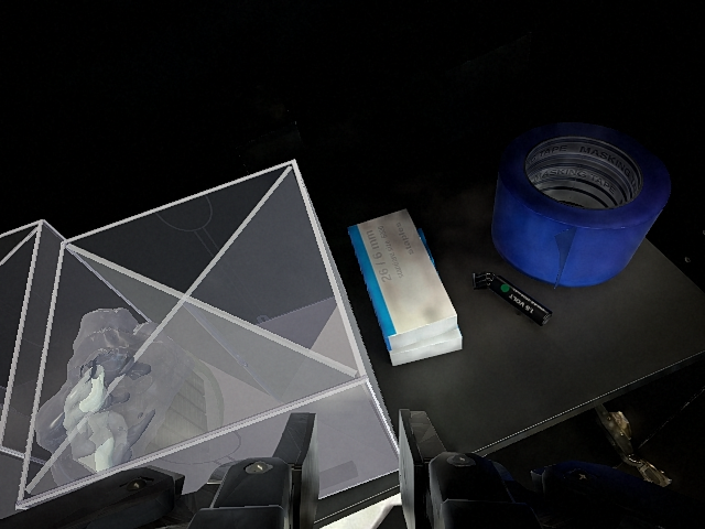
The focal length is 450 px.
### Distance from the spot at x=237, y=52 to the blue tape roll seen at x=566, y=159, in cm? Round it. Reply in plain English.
46 cm

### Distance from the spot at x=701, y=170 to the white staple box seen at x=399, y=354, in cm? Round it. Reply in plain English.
24 cm

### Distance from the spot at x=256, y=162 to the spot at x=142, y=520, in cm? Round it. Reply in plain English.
46 cm

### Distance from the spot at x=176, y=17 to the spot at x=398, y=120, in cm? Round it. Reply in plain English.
31 cm

